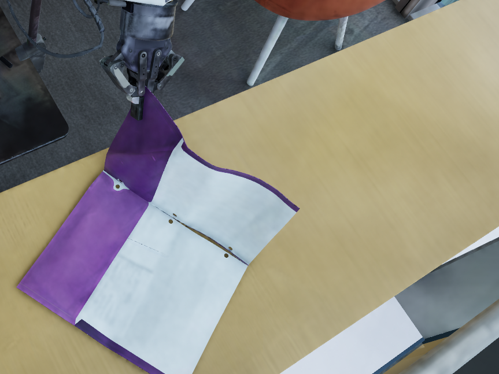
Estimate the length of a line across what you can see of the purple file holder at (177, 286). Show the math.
Real span ≈ 29.4 cm
Edge pixels: (86, 191), (236, 287)
Span in pixels = √((236 − 86)² + (287 − 191)²) = 178 px
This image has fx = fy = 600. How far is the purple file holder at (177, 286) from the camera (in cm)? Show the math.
Distance = focal length × real span ÷ span in pixels = 600 × 29.4 ÷ 178 = 99.1 cm
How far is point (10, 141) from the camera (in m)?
1.027
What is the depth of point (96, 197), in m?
1.000
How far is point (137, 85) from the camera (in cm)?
84.3
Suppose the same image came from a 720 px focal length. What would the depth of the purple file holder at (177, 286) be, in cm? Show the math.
Distance = focal length × real span ÷ span in pixels = 720 × 29.4 ÷ 178 = 118.9 cm
